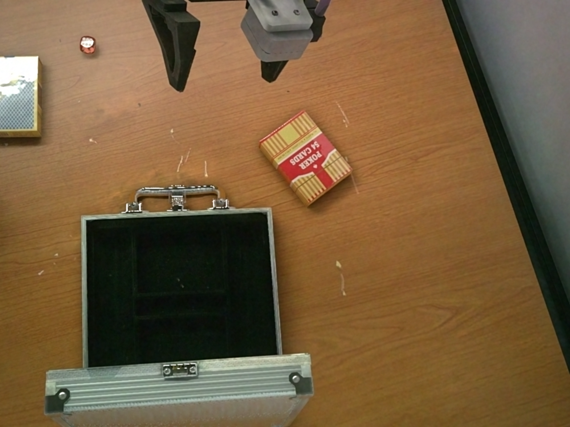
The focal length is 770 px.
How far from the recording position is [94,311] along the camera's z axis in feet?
2.675

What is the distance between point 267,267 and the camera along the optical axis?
846 mm

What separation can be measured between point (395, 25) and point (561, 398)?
0.483 m

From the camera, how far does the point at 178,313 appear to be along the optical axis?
2.768 feet

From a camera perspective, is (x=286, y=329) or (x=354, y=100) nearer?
(x=286, y=329)

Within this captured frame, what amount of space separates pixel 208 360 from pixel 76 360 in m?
0.273

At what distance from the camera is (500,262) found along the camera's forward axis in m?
0.902

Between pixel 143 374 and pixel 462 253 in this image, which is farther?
pixel 462 253

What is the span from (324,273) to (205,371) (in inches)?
11.69

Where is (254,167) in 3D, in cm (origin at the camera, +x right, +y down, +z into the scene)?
(-3.6, -5.4, 89.7)

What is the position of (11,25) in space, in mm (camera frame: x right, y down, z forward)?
(-321, -221, 905)

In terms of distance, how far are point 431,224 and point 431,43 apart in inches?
9.08

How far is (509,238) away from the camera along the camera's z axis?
2.985 ft

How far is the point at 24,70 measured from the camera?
87.3cm

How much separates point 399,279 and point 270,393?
0.321 m

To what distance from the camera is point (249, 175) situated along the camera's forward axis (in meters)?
0.894

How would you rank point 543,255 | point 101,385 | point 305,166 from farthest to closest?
point 543,255 → point 305,166 → point 101,385

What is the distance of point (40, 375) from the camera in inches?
32.22

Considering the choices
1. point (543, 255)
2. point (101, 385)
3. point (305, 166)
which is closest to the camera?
point (101, 385)

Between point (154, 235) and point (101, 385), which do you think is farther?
point (154, 235)

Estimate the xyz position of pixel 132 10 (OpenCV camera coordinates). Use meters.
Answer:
(-0.183, -0.243, 0.926)

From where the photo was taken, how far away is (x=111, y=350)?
0.826 m

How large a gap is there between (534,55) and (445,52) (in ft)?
0.361
